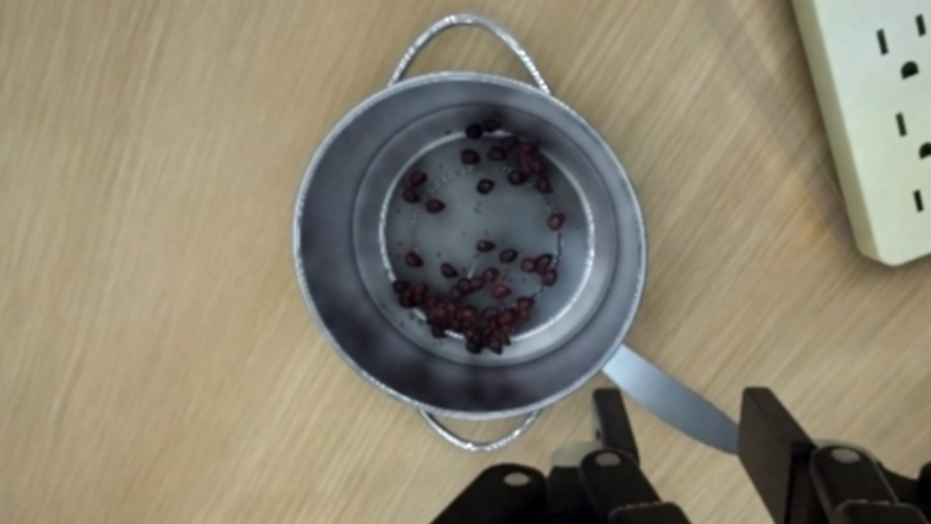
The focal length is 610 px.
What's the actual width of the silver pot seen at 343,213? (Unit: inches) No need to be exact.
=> 5
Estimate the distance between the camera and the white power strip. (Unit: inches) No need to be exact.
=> 8
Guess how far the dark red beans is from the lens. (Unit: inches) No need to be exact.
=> 11
